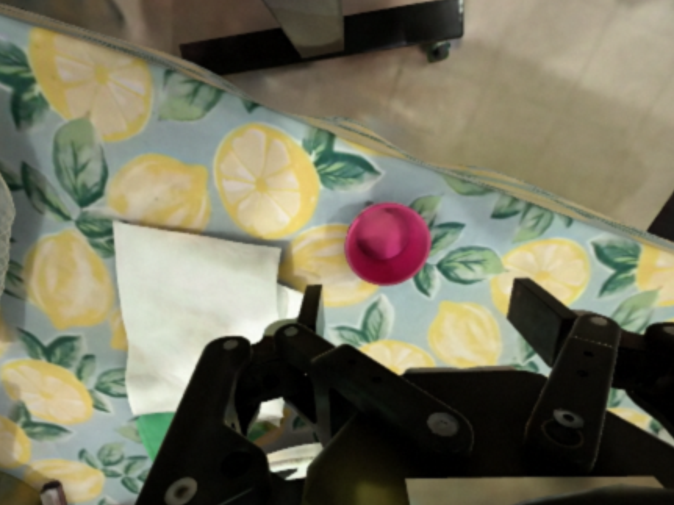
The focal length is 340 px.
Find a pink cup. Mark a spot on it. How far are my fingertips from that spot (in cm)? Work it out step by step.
Where the fingertips would meet: pixel (412, 288), depth: about 16.9 cm
Pink cup: pixel (391, 232), depth: about 25.8 cm
Forward = object depth - fingertip depth = 25.8 - 16.9 = 8.9 cm
Right of the fingertips: about 0.3 cm
Down from the fingertips: about -4.1 cm
Straight-line distance = sqrt(forward^2 + right^2 + down^2) = sqrt(8.9^2 + 0.3^2 + (-4.1)^2) = 9.8 cm
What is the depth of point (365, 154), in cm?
23.9
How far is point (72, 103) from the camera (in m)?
0.223
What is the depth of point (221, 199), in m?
0.250
